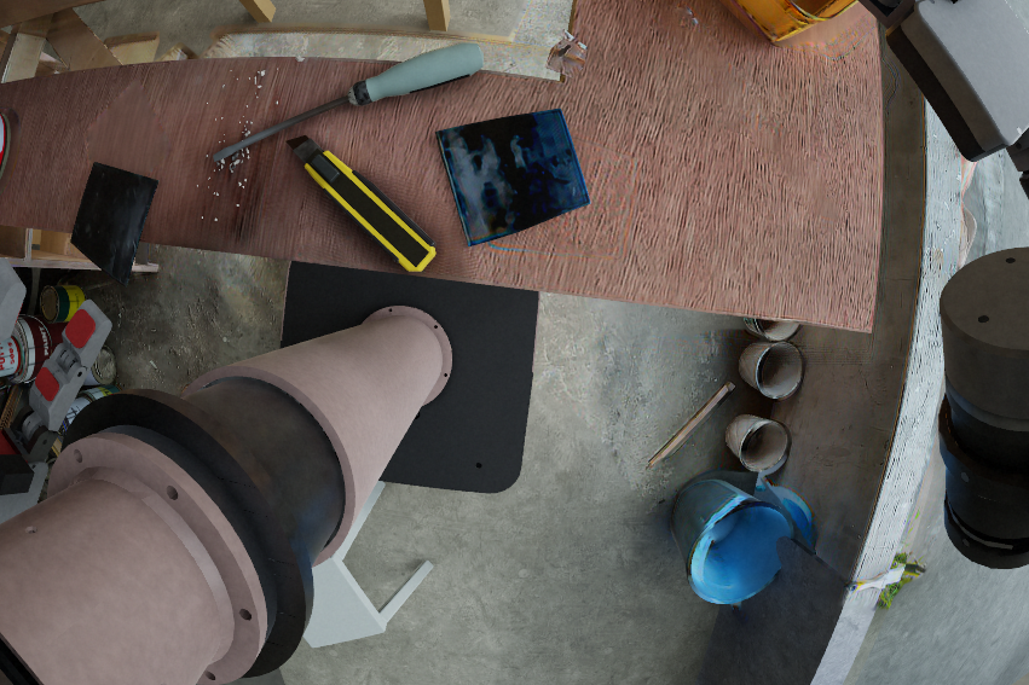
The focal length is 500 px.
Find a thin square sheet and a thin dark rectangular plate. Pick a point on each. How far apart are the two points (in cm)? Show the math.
Thin square sheet: pixel (486, 161), depth: about 36.3 cm
Thin dark rectangular plate: pixel (123, 193), depth: about 29.9 cm
Offset in the image plane: about 33.8 cm
Depth offset = 36.3 - 29.9 = 6.4 cm
Straight-line distance = sqrt(offset in the image plane^2 + depth offset^2) = sqrt(33.8^2 + 6.4^2) = 34.4 cm
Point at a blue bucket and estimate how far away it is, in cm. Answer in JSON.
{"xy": [726, 520], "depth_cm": 125.7}
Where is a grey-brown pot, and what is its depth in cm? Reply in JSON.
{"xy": [751, 437], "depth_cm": 126.0}
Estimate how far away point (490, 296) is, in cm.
88.6
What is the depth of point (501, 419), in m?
0.90
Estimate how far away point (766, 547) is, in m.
1.12
